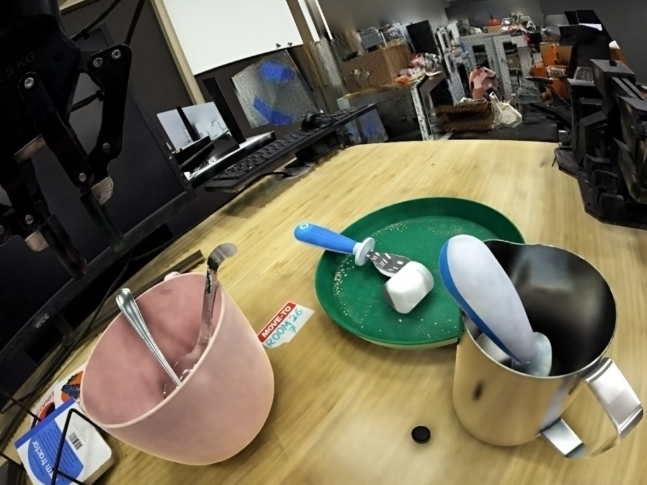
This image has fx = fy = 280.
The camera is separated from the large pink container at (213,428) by 5 inches.
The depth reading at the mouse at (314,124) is 23 inches.
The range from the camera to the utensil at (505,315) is 3 inches.
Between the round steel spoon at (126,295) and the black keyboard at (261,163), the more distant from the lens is the black keyboard.
